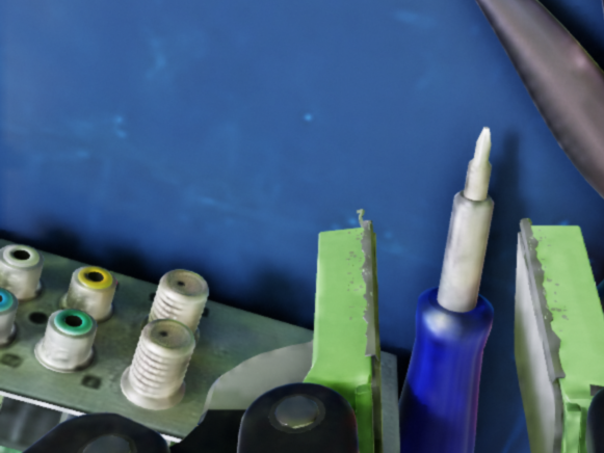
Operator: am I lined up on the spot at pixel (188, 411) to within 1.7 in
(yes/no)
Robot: no
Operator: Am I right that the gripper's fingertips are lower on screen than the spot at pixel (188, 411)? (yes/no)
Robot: no
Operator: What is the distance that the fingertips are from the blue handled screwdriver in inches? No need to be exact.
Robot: 2 in
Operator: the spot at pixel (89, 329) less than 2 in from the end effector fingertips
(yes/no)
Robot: no
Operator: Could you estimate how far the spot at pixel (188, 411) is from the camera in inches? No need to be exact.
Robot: 6 in
